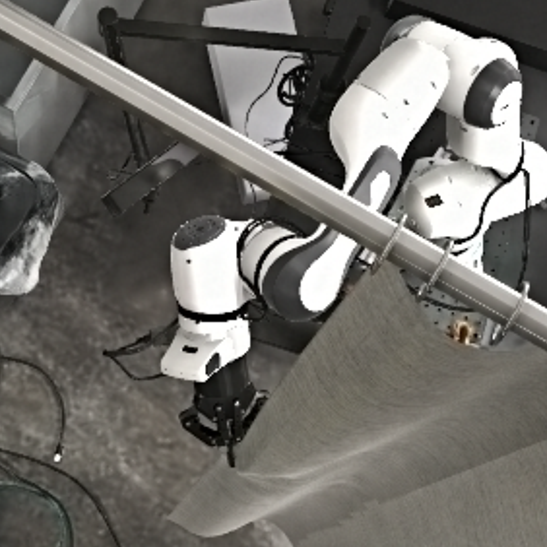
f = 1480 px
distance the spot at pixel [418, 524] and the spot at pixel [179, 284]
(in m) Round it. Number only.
0.5

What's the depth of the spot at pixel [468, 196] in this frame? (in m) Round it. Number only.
2.3

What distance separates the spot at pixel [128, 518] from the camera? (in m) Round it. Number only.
3.4

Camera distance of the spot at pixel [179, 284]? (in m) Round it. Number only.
1.9

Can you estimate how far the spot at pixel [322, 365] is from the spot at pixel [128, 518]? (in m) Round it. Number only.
2.1

